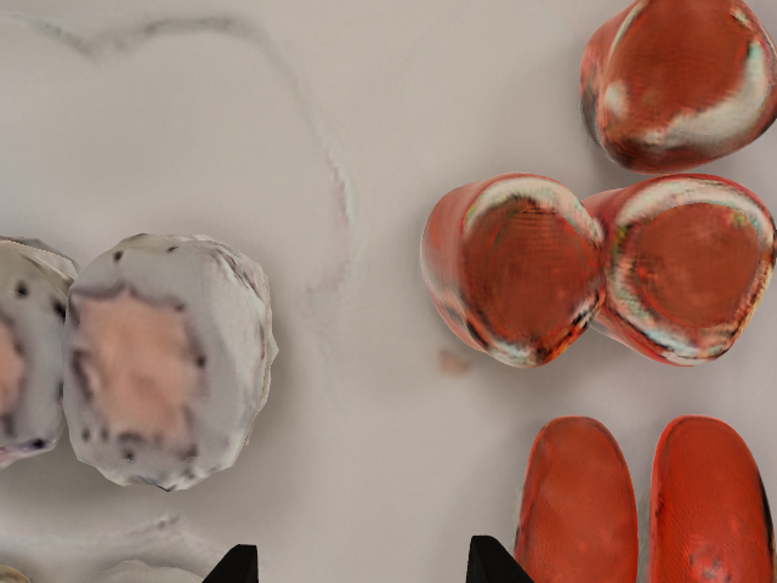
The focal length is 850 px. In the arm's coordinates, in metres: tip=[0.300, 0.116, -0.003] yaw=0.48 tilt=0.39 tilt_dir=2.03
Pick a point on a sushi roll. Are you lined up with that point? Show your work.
Sushi roll: pixel (182, 333)
Going straight down, the gripper lands at: (359, 444)
Offset right in the picture ≈ -0.031 m
Offset up in the picture ≈ 0.029 m
Picture right, in the arm's axes = (cos(yaw), sin(yaw)) = (cos(0.48), sin(0.48)) = (0.887, 0.462)
Picture up, in the arm's axes = (-sin(yaw), cos(yaw)) = (-0.462, 0.887)
Move = offset right * picture right + offset up * picture up = -0.031 * (0.887, 0.462) + 0.029 * (-0.462, 0.887) = (-0.041, 0.011) m
Goal = tip + move = (0.300, 0.116) + (-0.041, 0.011) = (0.259, 0.127) m
Length of the move = sqrt((-0.041)^2 + 0.011^2) = 0.042 m
Lined up (within 0.02 m)? 0.042 >= 0.02, so no
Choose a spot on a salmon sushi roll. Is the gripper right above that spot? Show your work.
Salmon sushi roll: pixel (673, 250)
Going straight down, the gripper lands at: (359, 444)
Offset right in the picture ≈ 0.055 m
Offset up in the picture ≈ 0.046 m
Picture right, in the arm's axes = (cos(yaw), sin(yaw)) = (cos(0.48), sin(0.48)) = (0.887, 0.462)
Picture up, in the arm's axes = (-sin(yaw), cos(yaw)) = (-0.462, 0.887)
Move = offset right * picture right + offset up * picture up = 0.055 * (0.887, 0.462) + 0.046 * (-0.462, 0.887) = (0.028, 0.066) m
Goal = tip + move = (0.300, 0.116) + (0.028, 0.066) = (0.328, 0.182) m
Length of the move = sqrt(0.028^2 + 0.066^2) = 0.072 m
Lined up (within 0.02 m)? 0.072 >= 0.02, so no
